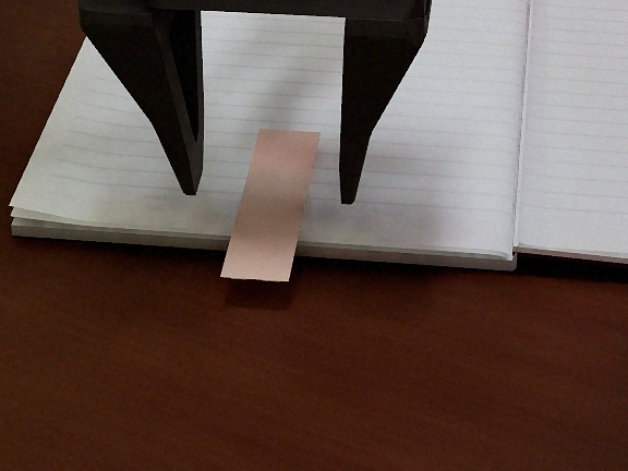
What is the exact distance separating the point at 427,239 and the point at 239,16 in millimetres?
141

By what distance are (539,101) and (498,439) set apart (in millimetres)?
146

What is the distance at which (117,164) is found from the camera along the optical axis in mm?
559

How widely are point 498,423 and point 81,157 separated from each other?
159 millimetres

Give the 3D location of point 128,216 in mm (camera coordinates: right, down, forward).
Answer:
(-53, -5, 537)

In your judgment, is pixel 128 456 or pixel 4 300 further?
pixel 4 300

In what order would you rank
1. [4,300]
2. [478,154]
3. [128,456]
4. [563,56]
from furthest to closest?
[563,56] > [478,154] > [4,300] > [128,456]

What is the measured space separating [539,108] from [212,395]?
0.156m

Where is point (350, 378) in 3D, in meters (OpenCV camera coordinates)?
(0.009, 0.037, 0.491)

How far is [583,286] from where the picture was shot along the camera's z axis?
20.60 inches

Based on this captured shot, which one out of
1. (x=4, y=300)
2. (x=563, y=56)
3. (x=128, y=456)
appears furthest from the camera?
(x=563, y=56)

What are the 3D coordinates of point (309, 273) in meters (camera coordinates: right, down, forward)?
(-0.001, 0.010, 0.529)

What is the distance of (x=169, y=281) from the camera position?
526mm

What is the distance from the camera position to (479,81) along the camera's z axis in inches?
23.54

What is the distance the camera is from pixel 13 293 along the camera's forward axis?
1.710 ft

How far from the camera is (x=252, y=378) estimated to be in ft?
1.611

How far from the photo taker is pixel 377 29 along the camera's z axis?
466 mm

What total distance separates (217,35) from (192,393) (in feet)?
0.567

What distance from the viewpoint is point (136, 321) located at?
1.677 ft

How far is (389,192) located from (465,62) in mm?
79

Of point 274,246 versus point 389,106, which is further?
point 389,106

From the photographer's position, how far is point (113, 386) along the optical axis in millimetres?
489

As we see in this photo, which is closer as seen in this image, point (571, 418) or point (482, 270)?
point (571, 418)
